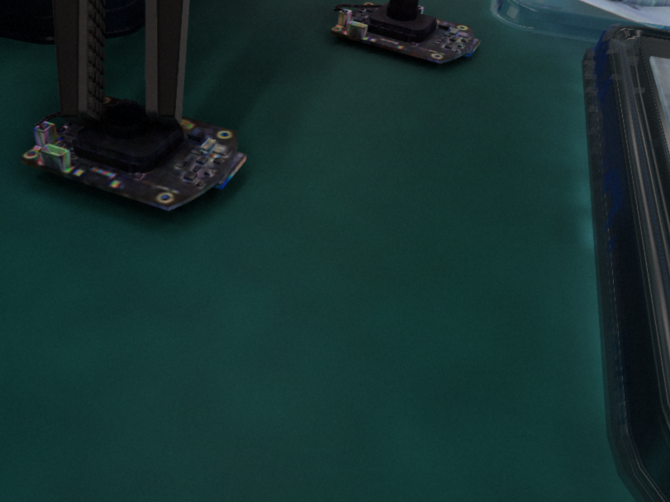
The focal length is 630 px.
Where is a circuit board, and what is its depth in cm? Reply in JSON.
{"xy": [178, 153], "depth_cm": 17.8}
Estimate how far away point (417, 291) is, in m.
0.15
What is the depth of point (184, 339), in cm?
13.6
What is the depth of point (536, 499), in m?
0.11
